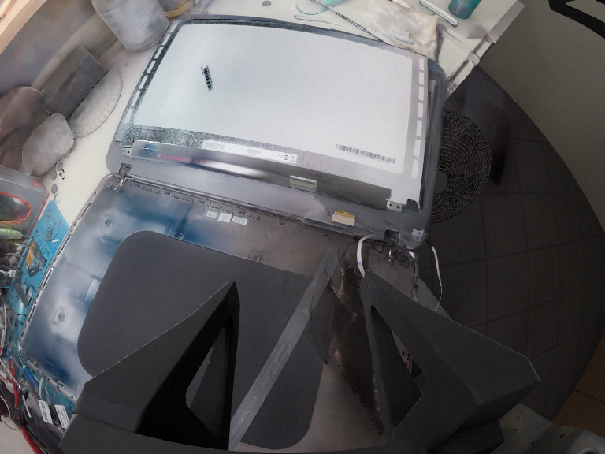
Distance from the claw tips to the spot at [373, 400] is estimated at 15.8 centimeters.
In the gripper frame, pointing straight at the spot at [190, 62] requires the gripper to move up.
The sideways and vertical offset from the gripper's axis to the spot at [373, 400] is 6.2 centimeters right and 14.5 centimeters down.
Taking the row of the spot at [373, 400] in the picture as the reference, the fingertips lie above it.
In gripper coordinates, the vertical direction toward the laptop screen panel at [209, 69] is up.
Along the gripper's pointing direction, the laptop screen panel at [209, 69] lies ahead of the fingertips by 25.1 centimeters.
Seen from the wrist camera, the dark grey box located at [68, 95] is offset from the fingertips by 34.2 centimeters left.
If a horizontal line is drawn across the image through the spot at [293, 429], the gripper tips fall above it.
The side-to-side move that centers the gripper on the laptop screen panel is 10.2 centimeters left.
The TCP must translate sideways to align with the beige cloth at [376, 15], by 11.9 centimeters right.
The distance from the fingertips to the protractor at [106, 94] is 40.2 centimeters.
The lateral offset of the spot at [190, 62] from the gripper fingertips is 12.9 centimeters left.
